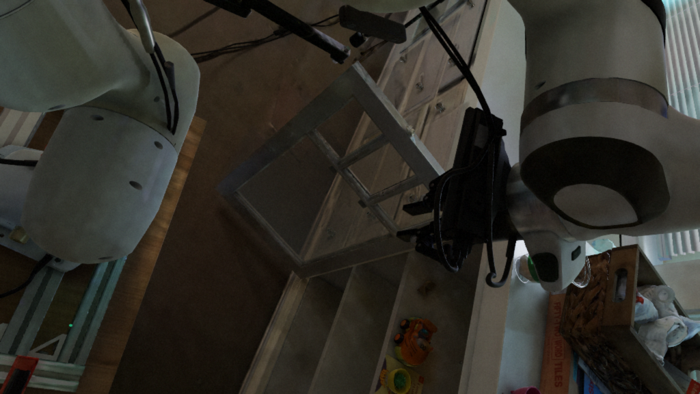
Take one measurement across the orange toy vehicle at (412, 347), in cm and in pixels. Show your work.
Physical span ~ 12.3 cm
Edge pixels: (409, 365), (419, 317)
Span in the image = sqrt((419 - 409)**2 + (365 - 317)**2) = 49 px
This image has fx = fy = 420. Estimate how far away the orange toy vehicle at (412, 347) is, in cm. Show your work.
Depth = focal length * physical span / span in the image = 420 * 12.3 / 49 = 105.4 cm
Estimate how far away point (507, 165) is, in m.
0.417
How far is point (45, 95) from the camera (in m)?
0.291
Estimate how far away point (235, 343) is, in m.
1.517
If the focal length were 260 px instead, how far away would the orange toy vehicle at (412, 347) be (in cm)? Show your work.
Depth = focal length * physical span / span in the image = 260 * 12.3 / 49 = 65.3 cm
